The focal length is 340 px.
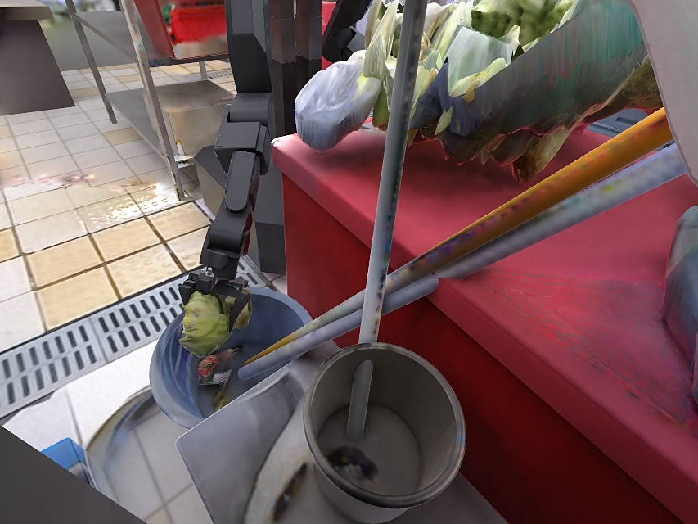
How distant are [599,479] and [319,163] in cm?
58.6

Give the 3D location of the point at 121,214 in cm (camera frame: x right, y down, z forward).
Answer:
(-93.8, -19.7, 135.6)

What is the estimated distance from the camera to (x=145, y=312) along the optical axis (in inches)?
40.24

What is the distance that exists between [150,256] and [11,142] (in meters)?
1.333

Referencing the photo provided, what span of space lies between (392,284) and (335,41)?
3.506ft

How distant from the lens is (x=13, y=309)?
98.0 centimetres

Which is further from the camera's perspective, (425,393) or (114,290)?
(114,290)

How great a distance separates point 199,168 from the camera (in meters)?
1.249

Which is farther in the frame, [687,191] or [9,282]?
[9,282]

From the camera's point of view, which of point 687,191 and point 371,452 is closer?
point 371,452

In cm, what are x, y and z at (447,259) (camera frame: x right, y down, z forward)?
(12.0, -0.4, 43.2)

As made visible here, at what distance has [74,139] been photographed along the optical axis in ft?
5.881

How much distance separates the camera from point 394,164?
438 mm

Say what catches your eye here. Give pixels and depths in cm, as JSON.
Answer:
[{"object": "light grey pole", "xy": [558, 221], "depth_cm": 36.9}, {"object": "yellow-white pole", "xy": [573, 179], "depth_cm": 34.1}]

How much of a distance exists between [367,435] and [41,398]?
32.93 inches

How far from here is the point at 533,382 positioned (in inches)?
15.34

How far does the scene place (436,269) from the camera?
0.449 meters

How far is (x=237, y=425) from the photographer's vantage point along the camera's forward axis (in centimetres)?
54.1
